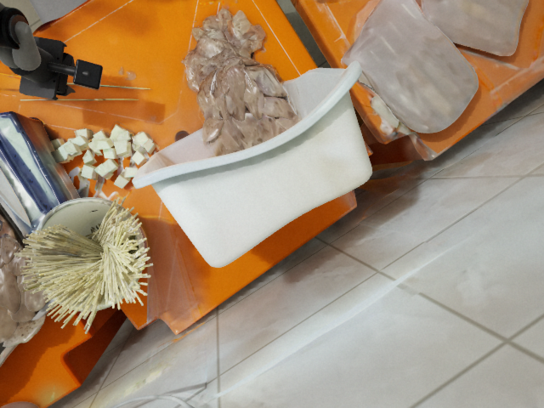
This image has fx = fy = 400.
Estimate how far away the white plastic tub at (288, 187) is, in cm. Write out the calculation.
Actual size ~ 29.3 cm
Opposite edges: (175, 218), (355, 111)
Size in the image = sqrt((355 - 175)**2 + (218 - 111)**2) = 209 px
Depth = focal length * actual size / size in the image = 400 * 29.3 / 209 = 56.1 cm
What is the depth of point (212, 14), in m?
0.901
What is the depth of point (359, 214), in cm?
106.3
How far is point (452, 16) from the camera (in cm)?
93.2
